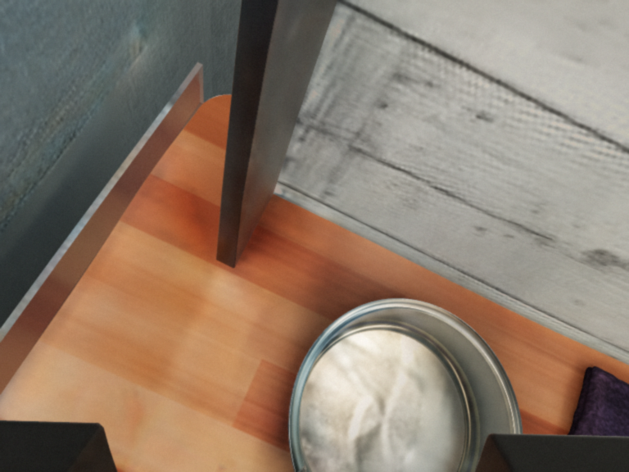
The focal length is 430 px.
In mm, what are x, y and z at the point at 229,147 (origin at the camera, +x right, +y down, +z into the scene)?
(-24, -25, 123)

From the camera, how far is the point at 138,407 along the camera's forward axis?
0.175m

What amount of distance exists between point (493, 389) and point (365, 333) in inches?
2.40

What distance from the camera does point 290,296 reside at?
0.206 m

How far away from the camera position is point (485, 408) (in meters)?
0.196

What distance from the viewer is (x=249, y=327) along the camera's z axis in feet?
0.644

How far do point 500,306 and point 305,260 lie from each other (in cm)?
10.9

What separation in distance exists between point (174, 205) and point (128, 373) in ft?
0.258

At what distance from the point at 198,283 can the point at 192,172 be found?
0.190 feet

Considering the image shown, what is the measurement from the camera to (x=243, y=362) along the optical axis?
0.190 m

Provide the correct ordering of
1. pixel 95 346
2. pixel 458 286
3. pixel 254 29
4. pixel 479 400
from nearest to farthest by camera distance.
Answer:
1. pixel 254 29
2. pixel 95 346
3. pixel 479 400
4. pixel 458 286

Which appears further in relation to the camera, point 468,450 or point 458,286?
point 458,286

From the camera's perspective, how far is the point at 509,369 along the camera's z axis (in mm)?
218

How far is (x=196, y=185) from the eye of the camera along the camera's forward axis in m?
0.214

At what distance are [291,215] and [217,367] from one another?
3.22 inches

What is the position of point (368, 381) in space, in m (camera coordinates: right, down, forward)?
(0.025, 0.068, 0.199)

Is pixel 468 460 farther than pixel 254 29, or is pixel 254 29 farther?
pixel 468 460

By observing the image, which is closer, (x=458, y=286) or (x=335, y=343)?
(x=335, y=343)

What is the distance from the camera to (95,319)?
0.600 feet

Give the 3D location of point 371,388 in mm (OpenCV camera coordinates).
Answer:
(26, 70, 198)

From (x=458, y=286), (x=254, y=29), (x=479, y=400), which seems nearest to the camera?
(x=254, y=29)

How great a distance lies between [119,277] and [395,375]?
0.135 m

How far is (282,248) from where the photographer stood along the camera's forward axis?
8.39 inches
